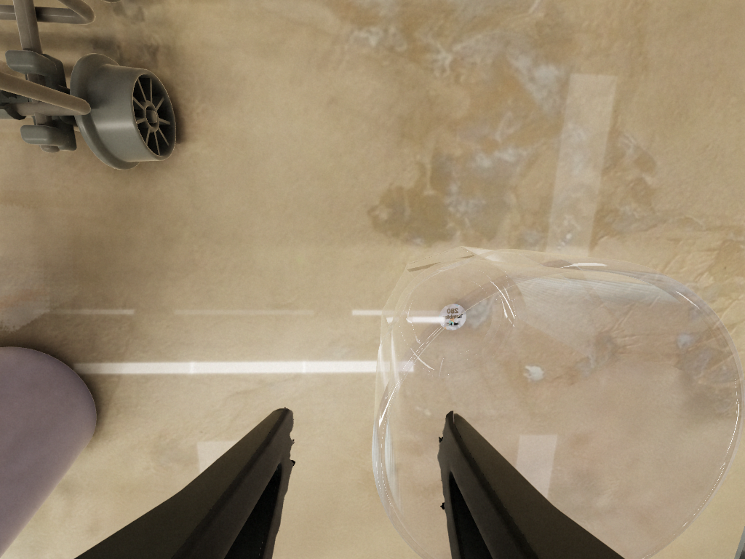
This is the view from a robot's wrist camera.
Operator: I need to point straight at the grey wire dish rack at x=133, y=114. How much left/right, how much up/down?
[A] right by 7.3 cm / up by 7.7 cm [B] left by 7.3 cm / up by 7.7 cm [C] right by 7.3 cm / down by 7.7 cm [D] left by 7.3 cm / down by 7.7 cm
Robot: [B]
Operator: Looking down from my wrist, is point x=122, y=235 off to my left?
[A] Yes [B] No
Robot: [A]
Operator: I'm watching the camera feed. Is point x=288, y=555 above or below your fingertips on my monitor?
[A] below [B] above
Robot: [A]
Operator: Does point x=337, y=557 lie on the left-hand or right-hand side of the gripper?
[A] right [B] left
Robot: [B]
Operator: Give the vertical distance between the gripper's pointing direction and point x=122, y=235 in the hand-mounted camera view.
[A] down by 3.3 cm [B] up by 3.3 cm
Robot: [B]
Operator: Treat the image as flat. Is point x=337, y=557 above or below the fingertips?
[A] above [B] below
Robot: [B]
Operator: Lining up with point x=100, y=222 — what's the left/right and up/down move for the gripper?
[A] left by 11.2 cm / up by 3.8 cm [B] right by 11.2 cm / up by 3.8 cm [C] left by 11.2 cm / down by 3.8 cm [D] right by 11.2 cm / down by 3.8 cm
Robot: [A]
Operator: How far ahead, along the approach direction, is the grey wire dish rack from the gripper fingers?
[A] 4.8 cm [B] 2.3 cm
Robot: [A]
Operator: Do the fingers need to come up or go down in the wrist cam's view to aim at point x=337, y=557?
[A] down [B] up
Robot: [A]
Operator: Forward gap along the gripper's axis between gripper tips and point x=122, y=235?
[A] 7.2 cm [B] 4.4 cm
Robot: [A]
